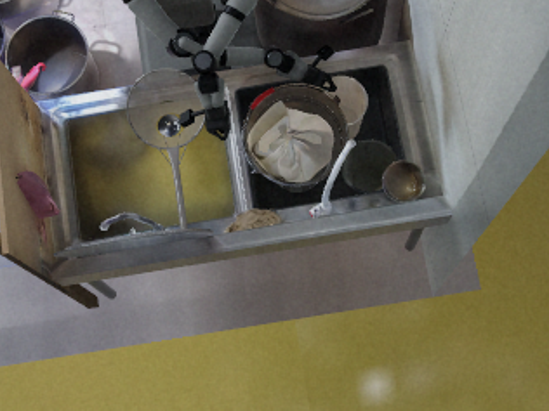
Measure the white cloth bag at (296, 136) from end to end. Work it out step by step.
Actual size ≈ 23.4 cm
Opposite edges: (264, 169), (317, 116)
Size in pixels = √((317 − 264)² + (169 − 116)²) = 75 px
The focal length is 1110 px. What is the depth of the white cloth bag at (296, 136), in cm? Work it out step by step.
Distance from the camera = focal length × actual size / size in pixels = 1110 × 23.4 / 75 = 346.3 cm
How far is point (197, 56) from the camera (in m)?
3.095
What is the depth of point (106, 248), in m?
3.354
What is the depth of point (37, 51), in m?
4.373
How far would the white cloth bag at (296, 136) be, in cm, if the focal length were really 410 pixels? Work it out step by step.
Distance from the camera = focal length × actual size / size in pixels = 410 × 23.4 / 75 = 127.9 cm
